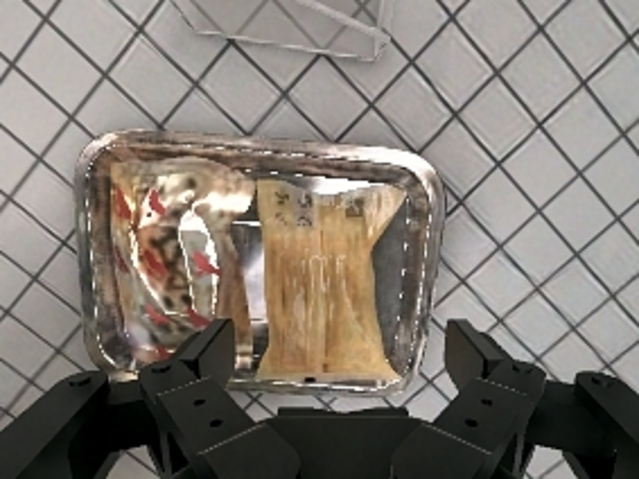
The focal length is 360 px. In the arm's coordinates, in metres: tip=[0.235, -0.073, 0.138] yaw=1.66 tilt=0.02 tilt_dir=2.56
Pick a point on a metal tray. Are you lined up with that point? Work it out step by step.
Metal tray: at (398, 245)
Spot straight below the gripper: (337, 279)
Error right in the image ≈ 0.046 m
Error up in the image ≈ 0.019 m
Image right, in the arm's axes = (cos(yaw), sin(yaw)) = (cos(1.66), sin(1.66)) = (-0.089, 0.996)
Image up, in the arm's axes = (-sin(yaw), cos(yaw)) = (-0.996, -0.089)
Move = error right × image right + error up × image up = 0.046 × (-0.089, 0.996) + 0.019 × (-0.996, -0.089) = (-0.023, 0.044) m
Target = tip + move = (0.235, -0.073) + (-0.023, 0.044) = (0.212, -0.029) m
Length of the move = √((-0.023)² + 0.044²) = 0.050 m
Lined up (within 0.02 m)? 0.050 ≥ 0.02, so no
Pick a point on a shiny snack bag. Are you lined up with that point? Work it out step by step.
Shiny snack bag: at (168, 238)
Spot straight below the gripper: (337, 279)
Error right in the image ≈ -0.114 m
Error up in the image ≈ 0.026 m
Image right, in the arm's axes = (cos(yaw), sin(yaw)) = (cos(1.66), sin(1.66)) = (-0.089, 0.996)
Image up, in the arm's axes = (-sin(yaw), cos(yaw)) = (-0.996, -0.089)
Move = error right × image right + error up × image up = -0.114 × (-0.089, 0.996) + 0.026 × (-0.996, -0.089) = (-0.016, -0.116) m
Target = tip + move = (0.235, -0.073) + (-0.016, -0.116) = (0.219, -0.189) m
Length of the move = √((-0.016)² + (-0.116)²) = 0.117 m
Lined up (within 0.02 m)? 0.117 ≥ 0.02, so no
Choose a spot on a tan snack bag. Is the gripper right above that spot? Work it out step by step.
Tan snack bag: at (321, 342)
Spot straight below the gripper: (337, 279)
Error right in the image ≈ -0.011 m
Error up in the image ≈ -0.045 m
Image right, in the arm's axes = (cos(yaw), sin(yaw)) = (cos(1.66), sin(1.66)) = (-0.089, 0.996)
Image up, in the arm's axes = (-sin(yaw), cos(yaw)) = (-0.996, -0.089)
Move = error right × image right + error up × image up = -0.011 × (-0.089, 0.996) + (-0.045) × (-0.996, -0.089) = (0.046, -0.007) m
Target = tip + move = (0.235, -0.073) + (0.046, -0.007) = (0.281, -0.080) m
Length of the move = √(0.046² + (-0.007)²) = 0.047 m
Lined up (within 0.02 m)? 0.047 ≥ 0.02, so no
